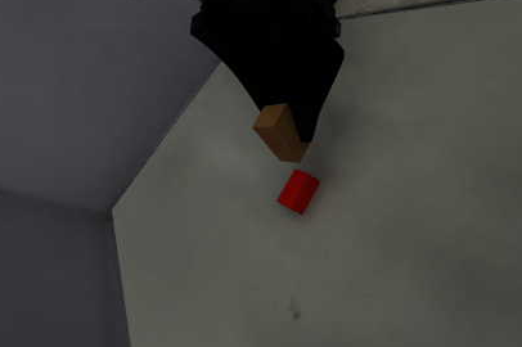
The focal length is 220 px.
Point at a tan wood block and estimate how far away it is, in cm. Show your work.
Position in the image: (284, 138)
Edge pixels: (263, 108), (303, 157)
Apparent size = √((303 − 263)² + (157 − 108)²) = 63 px
True size ≈ 5.7 cm
Distance from the camera = focal length × true size / apparent size = 220 × 5.7 / 63 = 19.9 cm
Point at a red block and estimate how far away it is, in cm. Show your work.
Position in the image: (295, 193)
Edge pixels: (285, 206), (305, 172)
Apparent size = √((305 − 285)² + (206 − 172)²) = 39 px
True size ≈ 5.1 cm
Distance from the camera = focal length × true size / apparent size = 220 × 5.1 / 39 = 28.8 cm
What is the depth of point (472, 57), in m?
0.254
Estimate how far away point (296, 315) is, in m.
0.241
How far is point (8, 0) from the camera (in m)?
0.481
